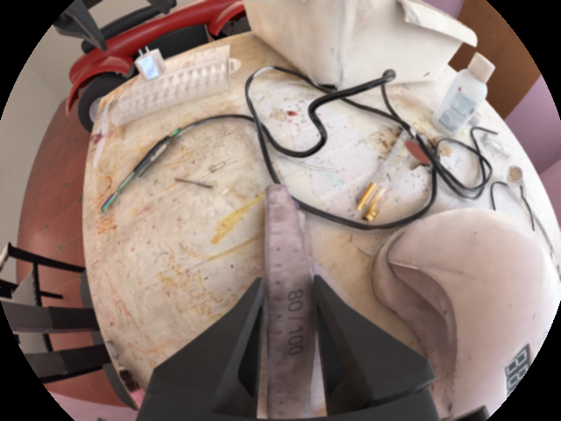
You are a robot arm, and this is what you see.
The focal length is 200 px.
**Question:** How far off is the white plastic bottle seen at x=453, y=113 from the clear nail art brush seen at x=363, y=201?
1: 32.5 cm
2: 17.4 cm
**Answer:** 2

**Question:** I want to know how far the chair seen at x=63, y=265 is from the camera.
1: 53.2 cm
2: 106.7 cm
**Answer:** 1

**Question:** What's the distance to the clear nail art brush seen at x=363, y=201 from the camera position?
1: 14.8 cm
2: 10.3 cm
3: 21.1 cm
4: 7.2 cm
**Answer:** 1

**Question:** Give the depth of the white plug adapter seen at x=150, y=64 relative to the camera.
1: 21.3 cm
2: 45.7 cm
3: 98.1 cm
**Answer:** 1

